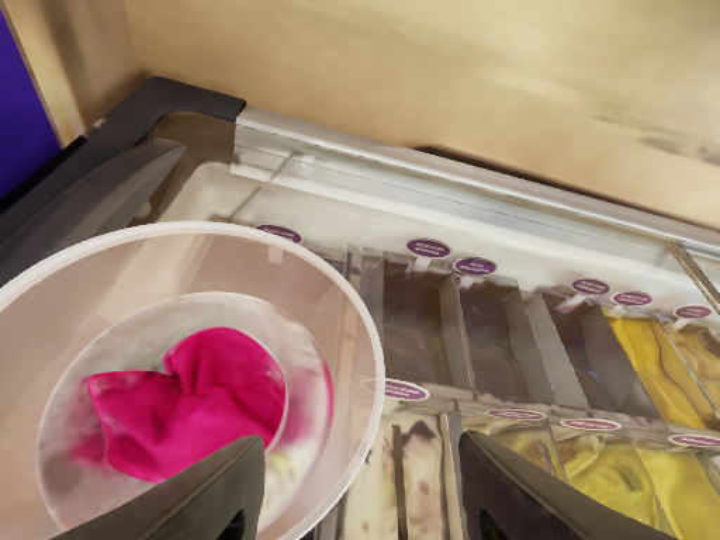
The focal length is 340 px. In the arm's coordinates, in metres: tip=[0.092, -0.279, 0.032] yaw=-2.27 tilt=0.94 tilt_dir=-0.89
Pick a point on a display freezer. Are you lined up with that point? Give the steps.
Display freezer: pixel (26, 203)
Going straight down, the gripper lands at: (307, 510)
Offset right in the picture ≈ -0.236 m
Offset up in the picture ≈ 0.200 m
Picture right, in the arm's axes = (cos(yaw), sin(yaw)) = (cos(-2.27), sin(-2.27)) = (-0.644, -0.765)
Picture up, in the arm's axes = (-sin(yaw), cos(yaw)) = (0.765, -0.644)
Move = offset right × picture right + offset up × picture up = -0.236 × (-0.644, -0.765) + 0.200 × (0.765, -0.644) = (0.305, 0.052) m
New position = tip + move = (0.092, -0.279) + (0.305, 0.052) = (0.397, -0.227) m
Length of the move = √(0.305² + 0.052²) = 0.309 m
Lined up (within 0.02 m)? 0.309 ≥ 0.02, so no
